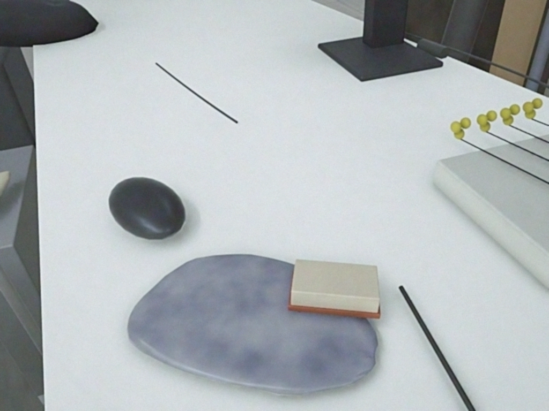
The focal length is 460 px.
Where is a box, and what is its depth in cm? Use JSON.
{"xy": [513, 178], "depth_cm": 41.6}
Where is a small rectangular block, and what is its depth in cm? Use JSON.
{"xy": [346, 287], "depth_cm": 31.9}
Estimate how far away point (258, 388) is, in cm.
28.6
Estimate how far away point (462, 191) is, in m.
0.419
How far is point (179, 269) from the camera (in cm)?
36.7
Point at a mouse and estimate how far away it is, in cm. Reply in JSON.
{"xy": [157, 215], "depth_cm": 39.8}
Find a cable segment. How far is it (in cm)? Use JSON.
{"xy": [424, 326], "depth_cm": 31.9}
